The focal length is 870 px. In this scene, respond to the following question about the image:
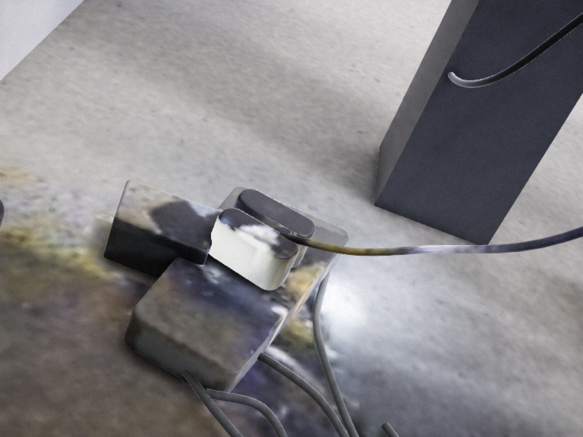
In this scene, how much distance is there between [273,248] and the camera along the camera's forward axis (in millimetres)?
750

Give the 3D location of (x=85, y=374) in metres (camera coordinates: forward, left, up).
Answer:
(0.670, 0.158, -0.120)

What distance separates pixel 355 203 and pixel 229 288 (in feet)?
0.938

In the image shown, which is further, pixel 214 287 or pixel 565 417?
pixel 565 417

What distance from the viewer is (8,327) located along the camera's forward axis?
0.680m

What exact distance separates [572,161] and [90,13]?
72.0 centimetres

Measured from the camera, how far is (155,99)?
1022mm

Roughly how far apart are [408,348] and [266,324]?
16.7 centimetres

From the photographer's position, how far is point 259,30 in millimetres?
1271

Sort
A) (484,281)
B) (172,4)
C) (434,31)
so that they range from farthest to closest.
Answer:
(434,31) > (172,4) > (484,281)

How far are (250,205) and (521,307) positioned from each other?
0.346 meters

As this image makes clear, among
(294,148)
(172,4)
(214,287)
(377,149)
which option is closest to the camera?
(214,287)

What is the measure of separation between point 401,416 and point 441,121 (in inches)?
13.14

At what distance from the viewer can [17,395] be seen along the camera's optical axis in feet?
2.078

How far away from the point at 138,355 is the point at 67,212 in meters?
0.178

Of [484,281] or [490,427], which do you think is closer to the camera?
[490,427]

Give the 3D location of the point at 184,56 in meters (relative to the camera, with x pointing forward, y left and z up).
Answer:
(1.129, 0.138, 0.209)

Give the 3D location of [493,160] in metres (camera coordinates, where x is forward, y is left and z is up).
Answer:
(0.951, -0.220, 0.063)

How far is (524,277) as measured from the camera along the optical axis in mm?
999

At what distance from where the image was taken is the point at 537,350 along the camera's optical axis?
2.943 ft

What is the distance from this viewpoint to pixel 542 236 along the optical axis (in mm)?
1088

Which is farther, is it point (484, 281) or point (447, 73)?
point (484, 281)

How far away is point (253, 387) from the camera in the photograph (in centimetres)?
72.0
